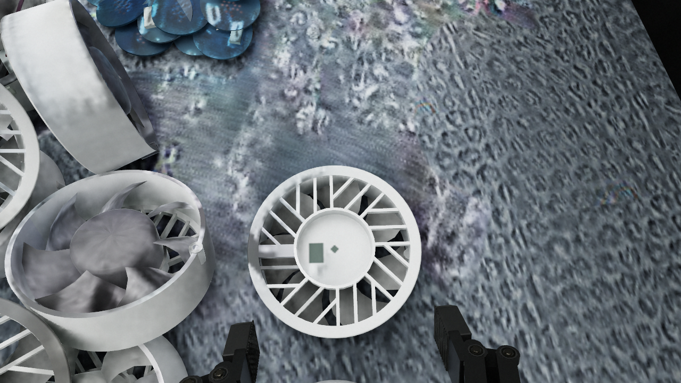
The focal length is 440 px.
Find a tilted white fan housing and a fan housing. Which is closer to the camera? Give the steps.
Tilted white fan housing: pixel (100, 107), depth ≈ 17.2 cm
Fan housing: pixel (340, 242), depth ≈ 19.6 cm
Depths: 17.2 < 19.6
Closer to the camera: tilted white fan housing
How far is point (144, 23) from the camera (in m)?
0.24
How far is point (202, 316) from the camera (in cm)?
20.6
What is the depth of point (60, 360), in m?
0.15
